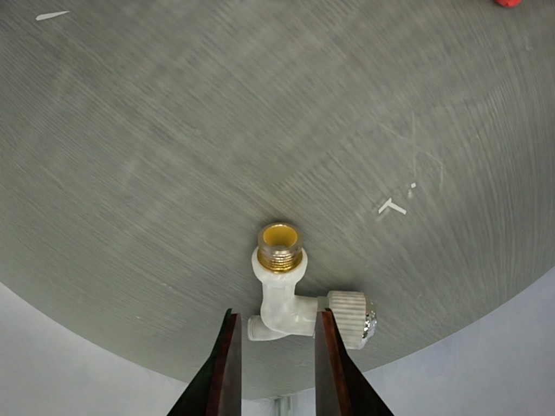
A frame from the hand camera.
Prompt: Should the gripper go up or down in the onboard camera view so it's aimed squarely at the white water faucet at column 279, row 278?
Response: Up

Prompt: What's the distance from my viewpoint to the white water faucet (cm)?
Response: 12.1 centimetres

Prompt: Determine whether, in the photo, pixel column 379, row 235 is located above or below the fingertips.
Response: Above

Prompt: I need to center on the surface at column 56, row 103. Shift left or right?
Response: Left

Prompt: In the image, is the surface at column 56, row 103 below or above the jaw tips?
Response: Above

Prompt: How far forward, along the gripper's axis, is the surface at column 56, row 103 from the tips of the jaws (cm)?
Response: 1.9 centimetres

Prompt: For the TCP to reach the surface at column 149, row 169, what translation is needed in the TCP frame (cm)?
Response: Left 6.2 centimetres / up 7.1 centimetres / forward 2.7 centimetres

